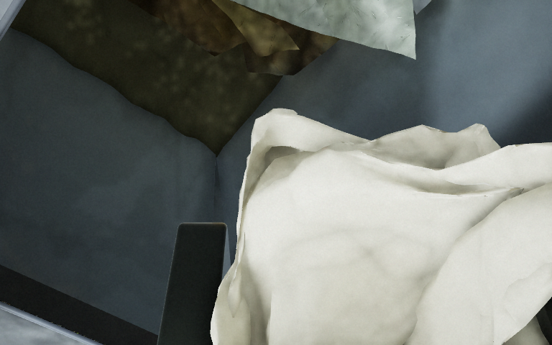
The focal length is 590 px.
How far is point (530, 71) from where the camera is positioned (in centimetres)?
25.4

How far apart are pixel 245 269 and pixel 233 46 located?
312 mm

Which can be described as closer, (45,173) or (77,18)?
(45,173)

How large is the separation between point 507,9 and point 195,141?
0.255 meters

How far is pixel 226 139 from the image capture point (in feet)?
1.514

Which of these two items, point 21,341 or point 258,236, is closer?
point 258,236

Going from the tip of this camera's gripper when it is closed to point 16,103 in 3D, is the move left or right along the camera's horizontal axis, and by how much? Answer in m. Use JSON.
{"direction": "left", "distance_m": 0.170}

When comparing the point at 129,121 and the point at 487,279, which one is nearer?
the point at 487,279

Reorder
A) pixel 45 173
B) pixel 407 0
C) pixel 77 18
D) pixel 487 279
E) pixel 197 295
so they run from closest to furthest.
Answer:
pixel 487 279 < pixel 197 295 < pixel 407 0 < pixel 45 173 < pixel 77 18

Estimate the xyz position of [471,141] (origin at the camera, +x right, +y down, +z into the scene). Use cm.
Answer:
(2.1, -0.3, 6.5)

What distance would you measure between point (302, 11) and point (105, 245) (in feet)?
0.552

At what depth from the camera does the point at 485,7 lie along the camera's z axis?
29.6 cm

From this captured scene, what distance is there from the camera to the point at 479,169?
0.181 feet

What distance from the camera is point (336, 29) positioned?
290 millimetres

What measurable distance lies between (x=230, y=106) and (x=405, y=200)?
0.394 meters

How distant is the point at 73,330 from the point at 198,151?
301mm

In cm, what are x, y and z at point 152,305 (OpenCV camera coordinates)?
(-6.9, 7.4, 33.1)

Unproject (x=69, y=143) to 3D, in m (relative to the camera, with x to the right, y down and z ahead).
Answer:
(-0.128, -0.018, 0.368)

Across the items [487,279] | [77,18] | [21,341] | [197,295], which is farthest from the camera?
[77,18]

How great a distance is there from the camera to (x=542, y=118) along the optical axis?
0.241 metres

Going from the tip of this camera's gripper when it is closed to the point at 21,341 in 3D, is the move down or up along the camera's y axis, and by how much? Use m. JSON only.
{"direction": "down", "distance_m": 0.031}

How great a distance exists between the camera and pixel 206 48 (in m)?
0.367

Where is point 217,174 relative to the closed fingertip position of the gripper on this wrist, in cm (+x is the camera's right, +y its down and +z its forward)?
(-5.9, -1.2, 35.6)

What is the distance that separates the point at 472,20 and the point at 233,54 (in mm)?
184

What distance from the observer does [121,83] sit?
0.434m

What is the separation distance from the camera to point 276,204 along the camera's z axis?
0.068m

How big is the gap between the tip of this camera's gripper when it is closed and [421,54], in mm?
246
